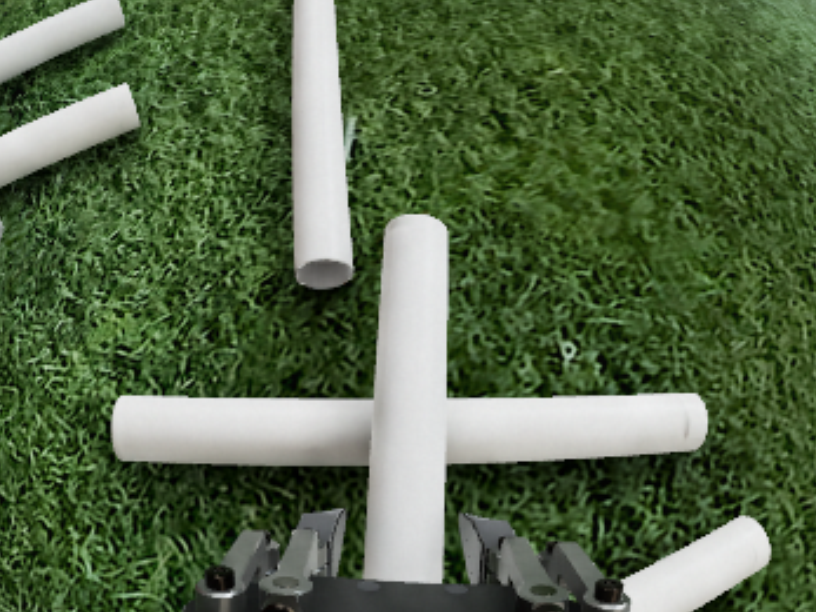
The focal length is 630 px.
Q: Distance of the white tube @ 405,344 from the lens? In m, please.
A: 0.249
Q: How far does the spot at pixel 123,481 sit from the gripper fingertips? In m, please.
A: 0.137
Q: Left/right offset of the spot at pixel 415,316 with respect to the end effector? In m, please.
A: 0.005 right
Q: how much to move the arm left or right and up or down so it lines up with the white tube @ 405,344
In m, please.
A: 0.001 right / 0.064 up
